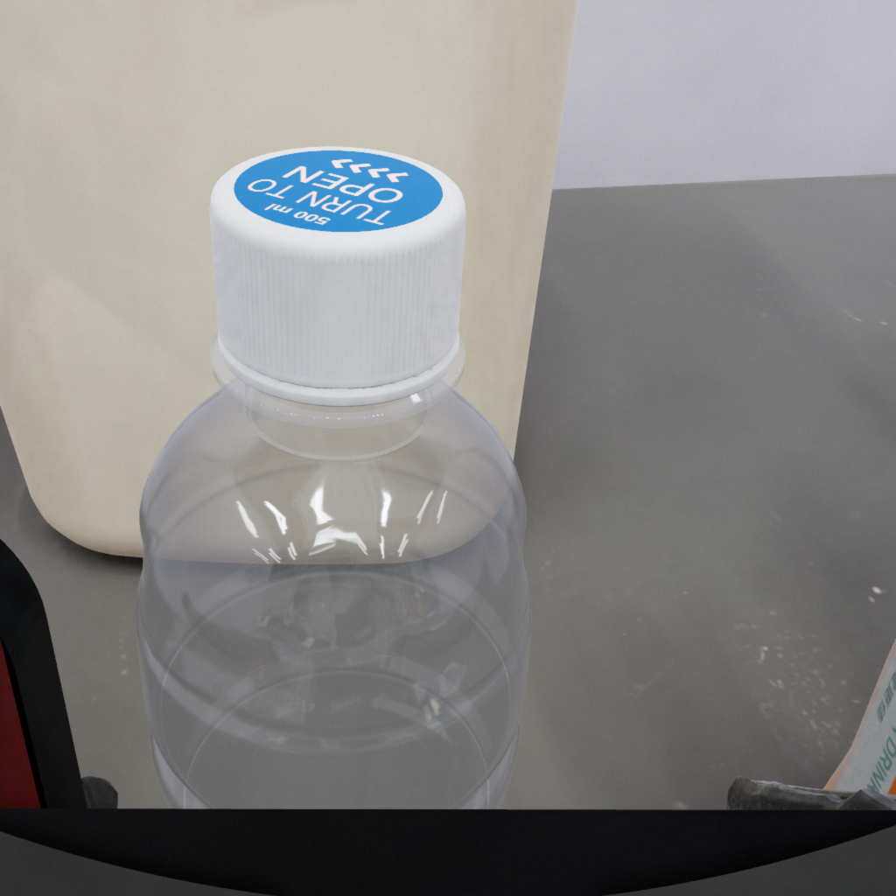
In the wrist cam view, is the spot at (131, 179) up or down from where the gripper points, and by how much? (in centimeters) No need to be exact. Return JSON. Use signs: + is up.
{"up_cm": 5}
Left or right of the claw is the spot at (795, 588)? Return JSON.
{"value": "right"}
From the jaws, how far left or right is the spot at (131, 179)? (in centimeters) No need to be exact. Return JSON. Positive means right.
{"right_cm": -8}
What's the distance to the spot at (795, 588) from the camera position? (in centimeters) No need to be exact. Return JSON.
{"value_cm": 37}
Left or right: where is the spot at (546, 285) relative to the jaws? Return JSON.
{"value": "right"}
Given the gripper's current pointing direction, how far ahead of the fingertips is the spot at (131, 179)? (in centimeters) No need to be exact. Return JSON.
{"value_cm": 16}
